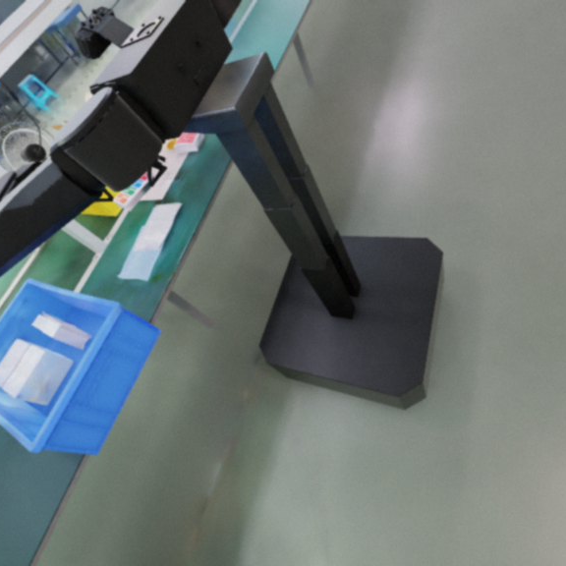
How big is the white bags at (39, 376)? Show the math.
Actual span: about 12.7 cm
Edge pixels: (17, 363), (57, 387)
Span in pixels = sqrt((57 - 17)^2 + (387 - 363)^2) = 47 px
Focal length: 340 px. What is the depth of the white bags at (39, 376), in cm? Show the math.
Distance from the camera = focal length * actual span / span in pixels = 340 * 12.7 / 47 = 91.9 cm
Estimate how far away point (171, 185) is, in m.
1.288
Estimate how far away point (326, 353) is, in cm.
121.9
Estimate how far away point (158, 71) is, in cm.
54.0
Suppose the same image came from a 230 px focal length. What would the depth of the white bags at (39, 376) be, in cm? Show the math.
Distance from the camera = focal length * actual span / span in pixels = 230 * 12.7 / 47 = 62.1 cm
